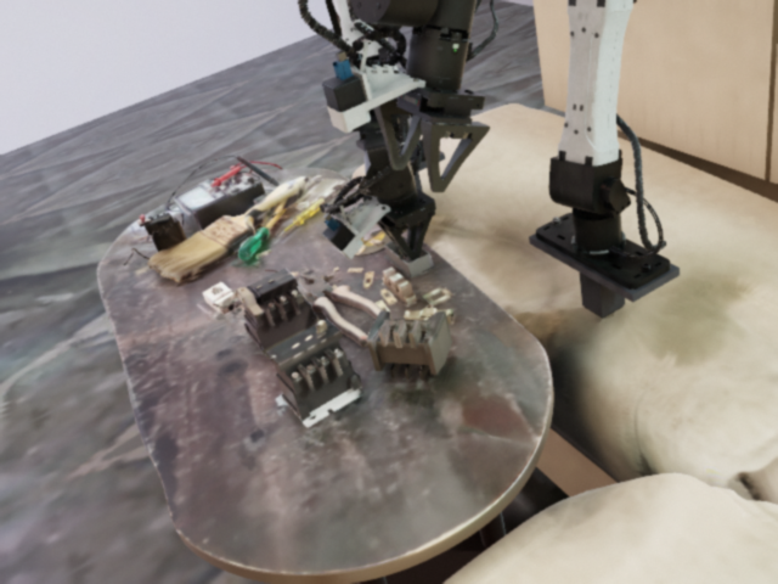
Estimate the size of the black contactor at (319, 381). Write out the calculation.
Physical span ≈ 10.2 cm
Edges: (294, 336), (336, 410)
Apparent span = √((336 - 294)² + (410 - 336)²) = 85 px
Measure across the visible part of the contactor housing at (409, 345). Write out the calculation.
Physical span ≈ 10.1 cm
Edges: (368, 345), (450, 345)
Apparent span = 450 - 368 = 82 px
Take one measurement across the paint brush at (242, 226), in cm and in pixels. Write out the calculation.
Physical span ≈ 29.2 cm
Edges: (159, 273), (303, 193)
Apparent span = √((303 - 159)² + (273 - 193)²) = 165 px
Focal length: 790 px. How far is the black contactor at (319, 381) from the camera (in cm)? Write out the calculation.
Distance from the camera = focal length · physical span / apparent span = 790 · 10.2 / 85 = 94.8 cm
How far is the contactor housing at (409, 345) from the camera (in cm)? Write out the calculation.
Distance from the camera = focal length · physical span / apparent span = 790 · 10.1 / 82 = 97.3 cm
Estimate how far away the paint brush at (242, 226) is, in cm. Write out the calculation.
Distance from the camera = focal length · physical span / apparent span = 790 · 29.2 / 165 = 139.8 cm
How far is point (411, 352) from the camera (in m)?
0.93
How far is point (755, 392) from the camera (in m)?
0.94
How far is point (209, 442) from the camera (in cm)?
94.1
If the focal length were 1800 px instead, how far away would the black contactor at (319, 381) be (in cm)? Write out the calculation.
Distance from the camera = focal length · physical span / apparent span = 1800 · 10.2 / 85 = 216.0 cm
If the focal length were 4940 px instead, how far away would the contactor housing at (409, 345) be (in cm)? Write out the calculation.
Distance from the camera = focal length · physical span / apparent span = 4940 · 10.1 / 82 = 608.5 cm
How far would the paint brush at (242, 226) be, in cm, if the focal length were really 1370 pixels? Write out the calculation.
Distance from the camera = focal length · physical span / apparent span = 1370 · 29.2 / 165 = 242.4 cm
